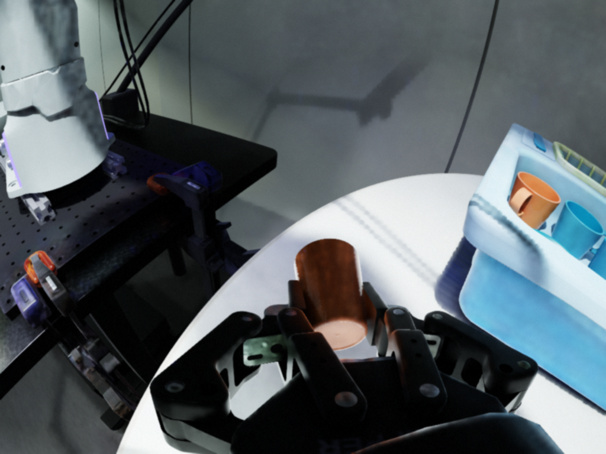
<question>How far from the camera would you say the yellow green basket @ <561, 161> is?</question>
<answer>258 millimetres</answer>
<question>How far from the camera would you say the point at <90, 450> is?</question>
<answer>720 millimetres</answer>
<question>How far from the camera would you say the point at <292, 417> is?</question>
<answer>68 millimetres</answer>
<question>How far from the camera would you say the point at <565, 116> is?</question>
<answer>540 millimetres</answer>
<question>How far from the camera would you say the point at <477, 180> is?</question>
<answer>410 millimetres</answer>
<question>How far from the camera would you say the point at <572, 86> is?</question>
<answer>489 millimetres</answer>
